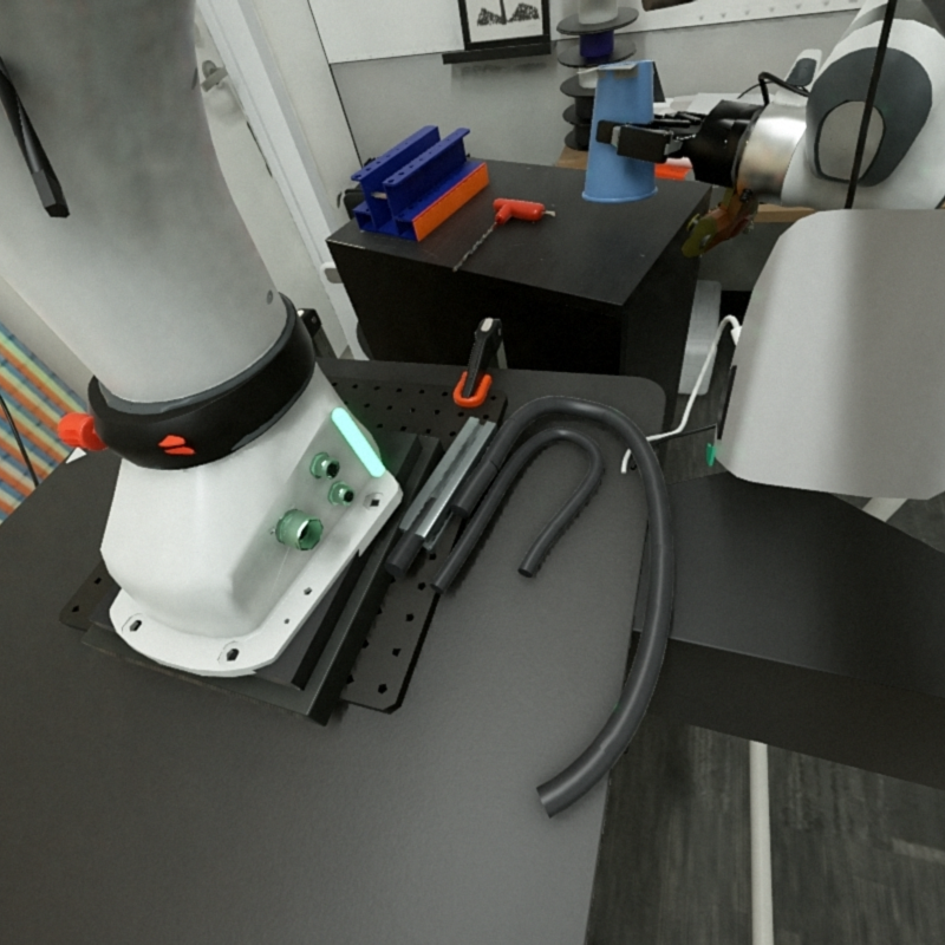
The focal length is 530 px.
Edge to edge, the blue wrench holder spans 135 mm.
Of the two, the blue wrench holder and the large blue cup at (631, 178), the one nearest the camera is the large blue cup.
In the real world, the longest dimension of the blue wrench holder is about 206 mm.
